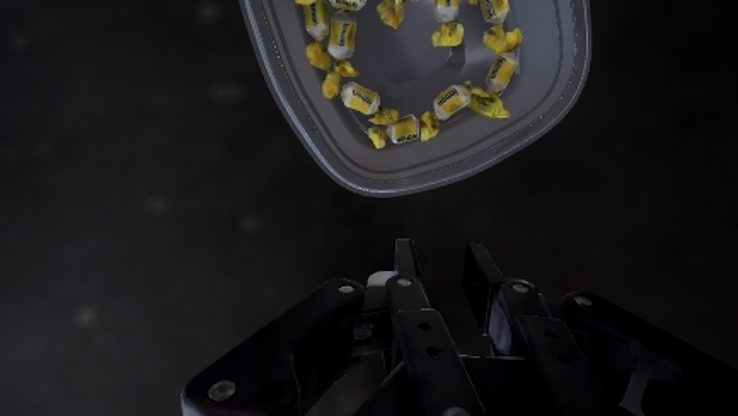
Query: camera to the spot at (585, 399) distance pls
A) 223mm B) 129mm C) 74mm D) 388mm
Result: C
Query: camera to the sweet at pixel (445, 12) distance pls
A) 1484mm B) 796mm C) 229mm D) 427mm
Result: C
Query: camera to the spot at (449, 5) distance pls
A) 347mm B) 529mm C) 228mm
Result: C
